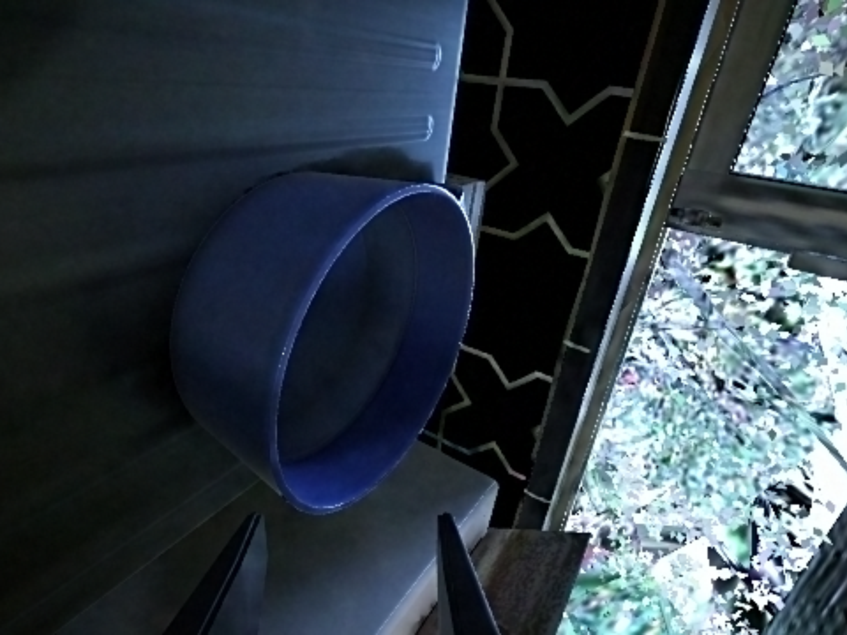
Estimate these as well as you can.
Prompt: Q: in the gripper's frame, how should the end effector translate to align with the point at (387, 60)?
Response: 0.004 metres to the right, then 0.110 metres up

Prompt: How far do I need to slide sideways to line up with the point at (597, 343)?
Response: 0.156 metres to the right

Prompt: sideways and vertical correction to aim the gripper at the point at (163, 237)?
Response: 0.054 metres to the left, then 0.054 metres up

Prompt: In this camera frame, is the blue round container at (359, 268) above or below where the gripper is pointing, i.e. should it move up or down?
Response: up

